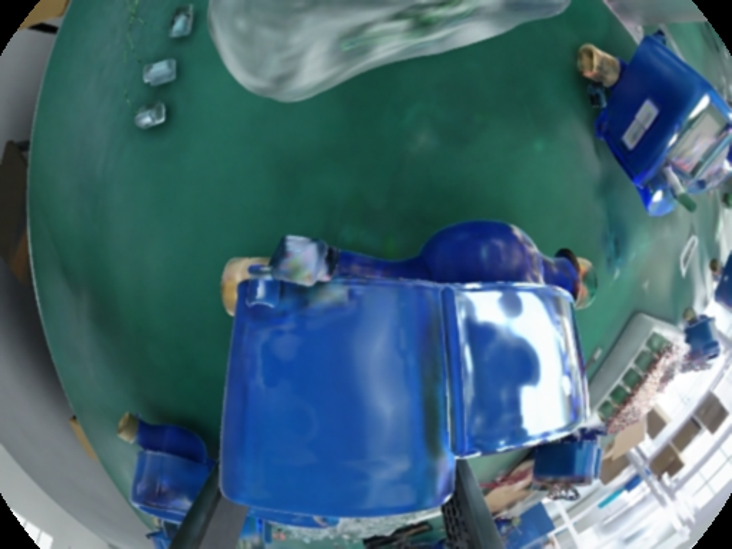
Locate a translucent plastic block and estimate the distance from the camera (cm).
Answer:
(149, 112), 12.6 cm

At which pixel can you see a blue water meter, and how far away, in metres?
[649,129], 0.113 metres

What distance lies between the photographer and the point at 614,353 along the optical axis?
31.5 centimetres

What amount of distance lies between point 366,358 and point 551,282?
105mm

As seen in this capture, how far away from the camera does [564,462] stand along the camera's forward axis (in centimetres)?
32.4

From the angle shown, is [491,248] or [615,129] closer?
[491,248]

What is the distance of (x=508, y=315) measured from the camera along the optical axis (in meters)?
0.089

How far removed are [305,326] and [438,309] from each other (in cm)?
4.1

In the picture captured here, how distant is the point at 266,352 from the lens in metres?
0.078

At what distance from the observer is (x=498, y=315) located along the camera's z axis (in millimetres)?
89

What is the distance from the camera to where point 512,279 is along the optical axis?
10.5cm

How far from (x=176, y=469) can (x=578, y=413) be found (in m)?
0.306

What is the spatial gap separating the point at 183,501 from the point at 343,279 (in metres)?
0.268

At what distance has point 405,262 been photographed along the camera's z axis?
136 millimetres

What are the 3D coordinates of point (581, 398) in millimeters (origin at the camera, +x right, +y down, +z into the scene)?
(83, 48, 85)

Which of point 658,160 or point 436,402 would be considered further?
point 658,160

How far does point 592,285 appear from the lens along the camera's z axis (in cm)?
12.7

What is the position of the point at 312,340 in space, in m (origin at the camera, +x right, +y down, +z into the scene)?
(-0.015, 0.019, 0.080)

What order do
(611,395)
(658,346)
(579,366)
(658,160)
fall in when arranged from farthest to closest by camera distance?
(611,395) > (658,346) > (658,160) > (579,366)
